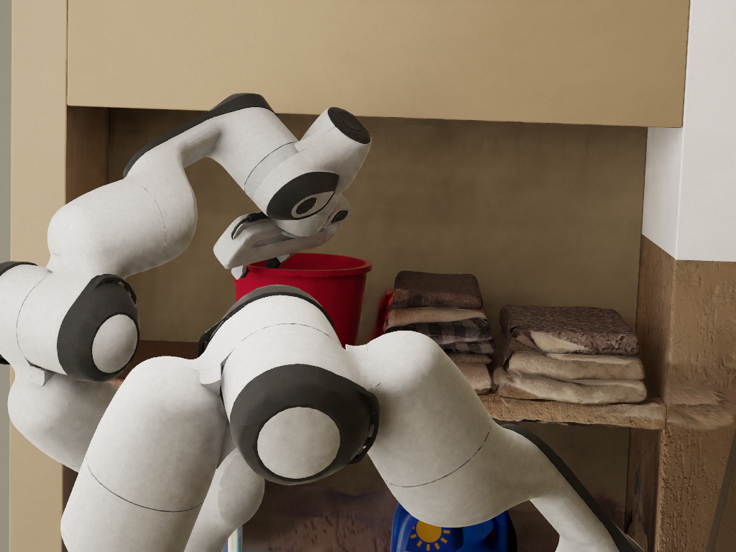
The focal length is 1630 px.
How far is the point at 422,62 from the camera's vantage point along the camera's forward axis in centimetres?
227.2

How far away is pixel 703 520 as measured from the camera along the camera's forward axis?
7.668 feet

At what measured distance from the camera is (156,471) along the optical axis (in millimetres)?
1354

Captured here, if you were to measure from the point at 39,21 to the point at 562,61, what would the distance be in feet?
2.41

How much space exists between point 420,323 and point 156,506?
100.2 cm

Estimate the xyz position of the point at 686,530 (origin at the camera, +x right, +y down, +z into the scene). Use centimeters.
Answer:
(45.7, 36.4, 234.0)

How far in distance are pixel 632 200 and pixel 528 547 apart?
59.6 centimetres

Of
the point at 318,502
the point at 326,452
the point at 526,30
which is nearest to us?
the point at 326,452

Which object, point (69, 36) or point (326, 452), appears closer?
point (326, 452)

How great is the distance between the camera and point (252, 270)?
7.533ft

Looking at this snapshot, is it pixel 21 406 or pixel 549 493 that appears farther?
pixel 21 406

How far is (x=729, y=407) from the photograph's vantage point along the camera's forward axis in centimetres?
231.2

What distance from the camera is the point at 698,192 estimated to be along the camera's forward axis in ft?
7.47

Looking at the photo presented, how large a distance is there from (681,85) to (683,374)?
405 mm

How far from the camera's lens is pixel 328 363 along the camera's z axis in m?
1.34

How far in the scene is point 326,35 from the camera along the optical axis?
2274 millimetres

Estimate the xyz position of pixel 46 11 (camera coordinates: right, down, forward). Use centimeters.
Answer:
(-45.1, -37.0, 229.0)
